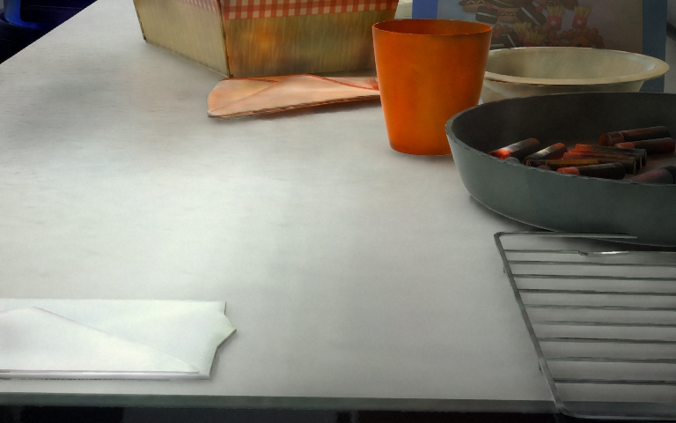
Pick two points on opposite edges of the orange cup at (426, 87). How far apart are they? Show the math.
Physical span ≈ 6.7 cm
Edge pixels: (378, 87), (482, 87)
Span in pixels = 482 - 378 = 104 px
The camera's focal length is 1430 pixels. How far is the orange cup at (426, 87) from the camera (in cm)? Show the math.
Depth = focal length × physical span / span in pixels = 1430 × 6.7 / 104 = 92.1 cm
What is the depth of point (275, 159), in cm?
91.3
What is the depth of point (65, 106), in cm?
107.5
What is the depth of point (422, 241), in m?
0.739
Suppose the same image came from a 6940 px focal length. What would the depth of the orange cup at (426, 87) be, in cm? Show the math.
Depth = focal length × physical span / span in pixels = 6940 × 6.7 / 104 = 447.1 cm
